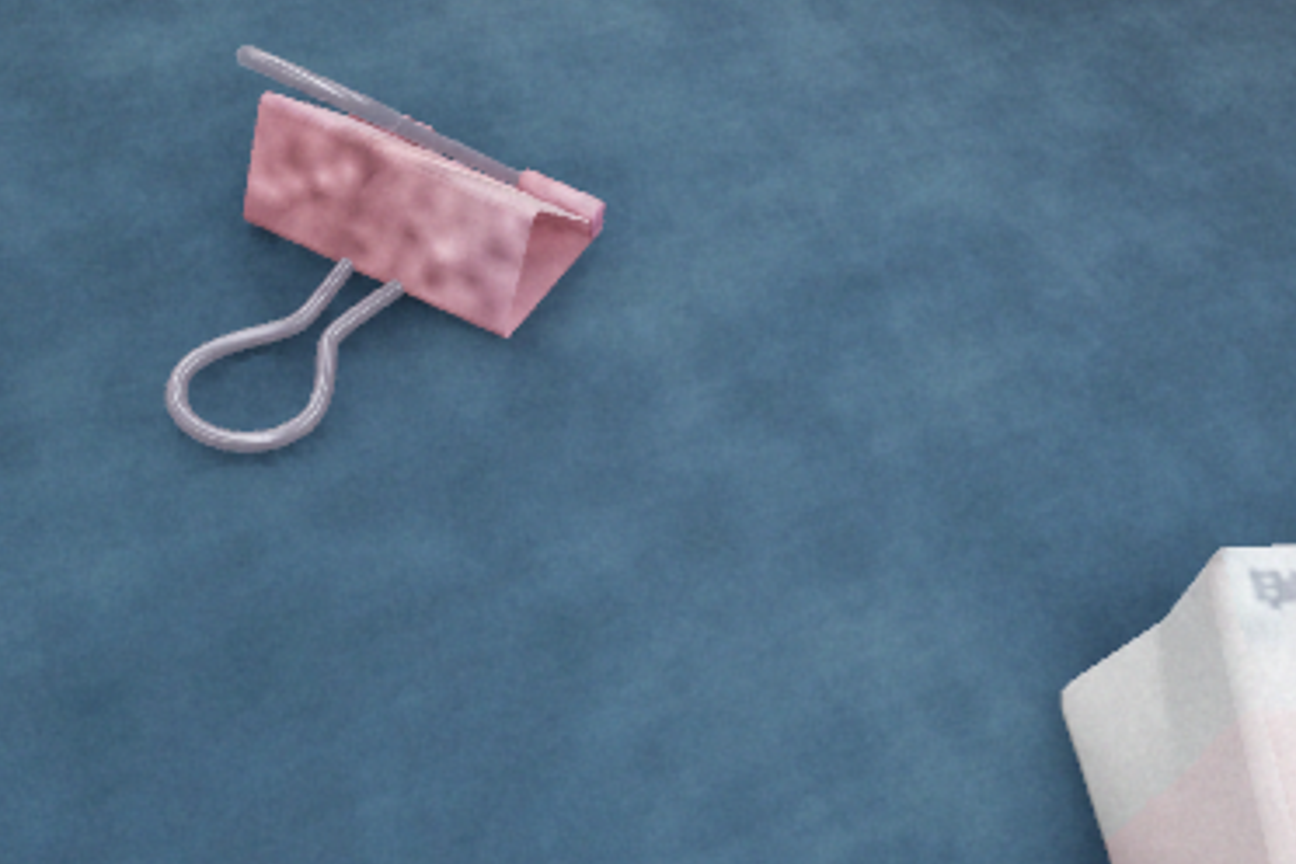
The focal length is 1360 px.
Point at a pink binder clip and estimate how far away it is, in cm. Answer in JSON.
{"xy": [402, 196], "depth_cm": 13.5}
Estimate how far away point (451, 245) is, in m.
0.14
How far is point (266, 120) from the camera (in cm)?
13.7
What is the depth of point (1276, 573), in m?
0.10
